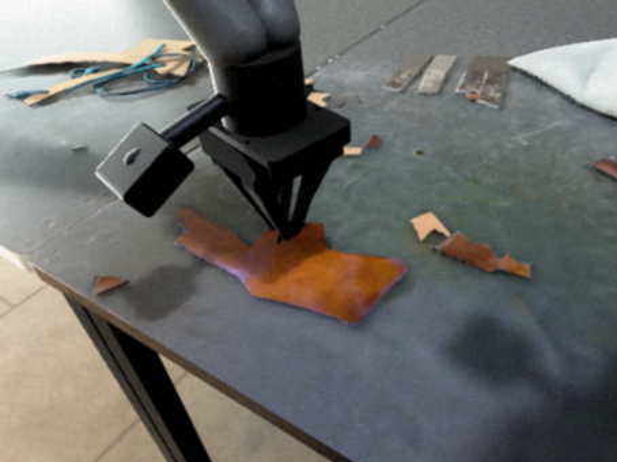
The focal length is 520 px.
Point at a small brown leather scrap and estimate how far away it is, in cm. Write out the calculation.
Position in the image: (489, 262)
Edge pixels: (444, 239), (531, 277)
Apparent span = √((531 − 444)² + (277 − 239)²) = 95 px
Physical span ≈ 7.2 cm
Distance from the camera = focal length × physical span ÷ apparent span = 520 × 7.2 ÷ 95 = 39.4 cm
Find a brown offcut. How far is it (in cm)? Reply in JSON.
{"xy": [101, 286], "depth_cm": 39.8}
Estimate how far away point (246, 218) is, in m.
0.456
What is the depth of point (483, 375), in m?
0.328
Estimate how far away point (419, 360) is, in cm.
33.8
